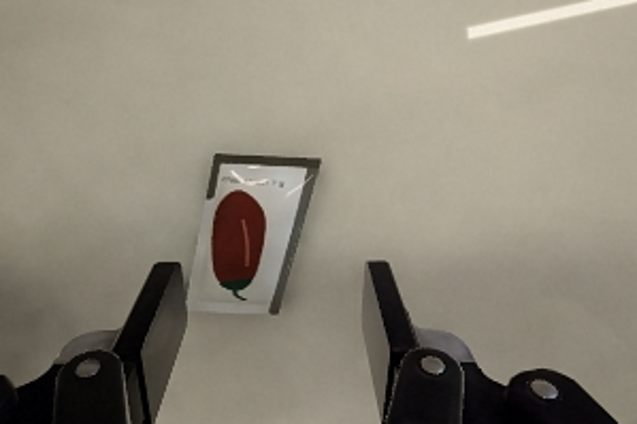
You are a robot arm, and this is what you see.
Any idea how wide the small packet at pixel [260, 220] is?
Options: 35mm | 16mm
35mm

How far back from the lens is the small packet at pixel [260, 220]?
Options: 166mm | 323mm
166mm

